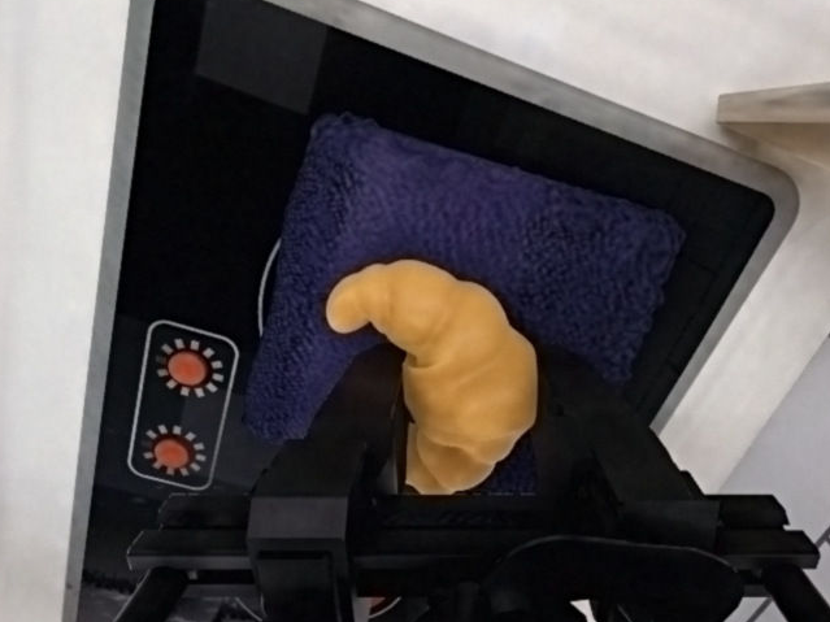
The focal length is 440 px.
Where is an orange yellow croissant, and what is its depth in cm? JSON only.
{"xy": [415, 300], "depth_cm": 9.2}
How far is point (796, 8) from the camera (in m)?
0.115
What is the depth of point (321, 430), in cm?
7.6
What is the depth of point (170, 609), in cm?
6.0
